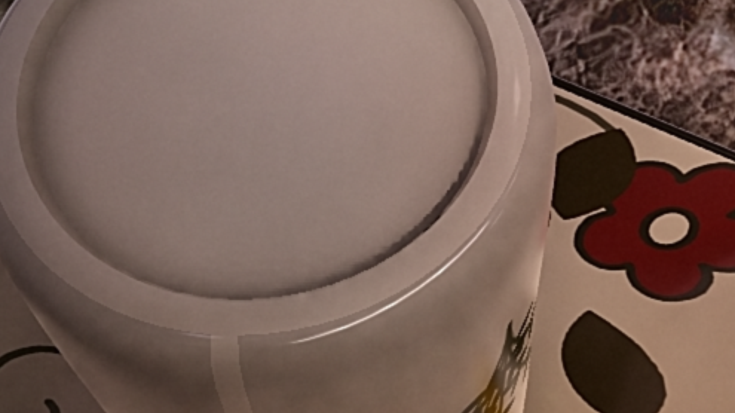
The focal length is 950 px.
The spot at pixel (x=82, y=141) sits 11.7 cm from the camera.
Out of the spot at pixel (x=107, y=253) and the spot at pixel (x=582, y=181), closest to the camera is the spot at pixel (x=107, y=253).
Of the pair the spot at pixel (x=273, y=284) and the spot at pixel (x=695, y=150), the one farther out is the spot at pixel (x=695, y=150).
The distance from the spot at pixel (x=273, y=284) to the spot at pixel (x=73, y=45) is 4.3 cm.
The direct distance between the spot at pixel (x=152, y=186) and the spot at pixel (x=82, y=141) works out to 1.1 cm.
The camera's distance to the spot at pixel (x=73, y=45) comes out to 12.4 cm.
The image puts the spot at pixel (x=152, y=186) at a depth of 11.4 cm.
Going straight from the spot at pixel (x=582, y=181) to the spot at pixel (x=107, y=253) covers 17.3 cm.
